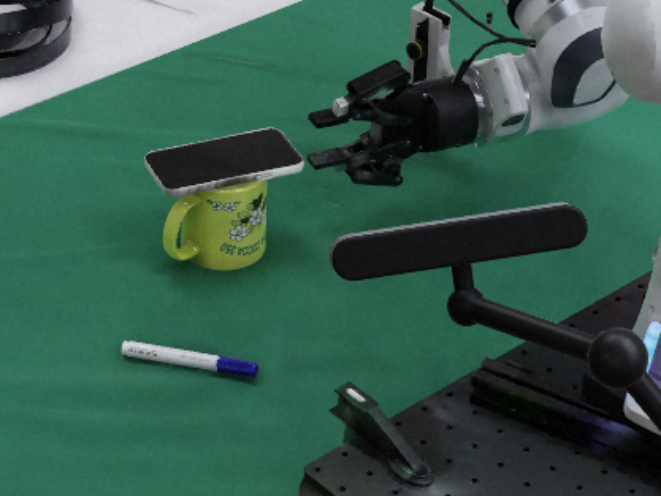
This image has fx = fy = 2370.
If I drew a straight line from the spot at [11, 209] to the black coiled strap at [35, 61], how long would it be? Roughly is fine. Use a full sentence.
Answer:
As the crow flies, the spot at [11, 209] to the black coiled strap at [35, 61] is 0.3 meters.
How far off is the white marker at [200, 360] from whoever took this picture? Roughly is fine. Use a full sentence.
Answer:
From the lens, the white marker at [200, 360] is about 2.2 meters away.
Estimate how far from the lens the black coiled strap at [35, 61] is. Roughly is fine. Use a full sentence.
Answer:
Judging by eye, the black coiled strap at [35, 61] is 2.7 meters from the camera.
